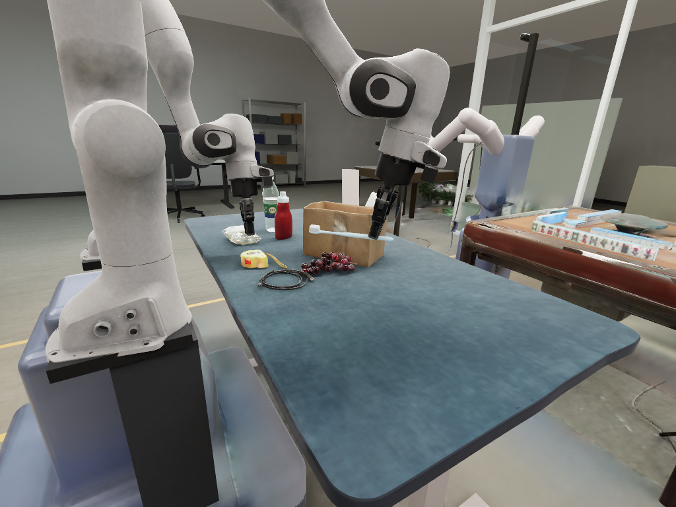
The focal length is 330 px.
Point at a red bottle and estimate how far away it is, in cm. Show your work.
Position in the image: (281, 234)
Edge pixels: (283, 202), (283, 239)
Apparent size = 239 - 202 = 37 px
Actual size: about 13.5 cm
Distance from the camera = focal length * actual size / apparent size = 330 * 13.5 / 37 = 120.4 cm
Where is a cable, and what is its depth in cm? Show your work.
Position in the image: (269, 286)
Edge pixels: (260, 279), (314, 279)
Apparent size = 314 - 260 = 54 px
Actual size: about 14.1 cm
Distance from the camera = focal length * actual size / apparent size = 330 * 14.1 / 54 = 86.2 cm
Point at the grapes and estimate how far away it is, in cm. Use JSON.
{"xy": [315, 267], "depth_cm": 91.1}
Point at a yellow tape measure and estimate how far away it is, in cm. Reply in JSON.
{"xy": [252, 258], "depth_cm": 93.7}
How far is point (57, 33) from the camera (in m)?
0.431
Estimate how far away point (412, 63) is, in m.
0.549
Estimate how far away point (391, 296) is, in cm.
80.2
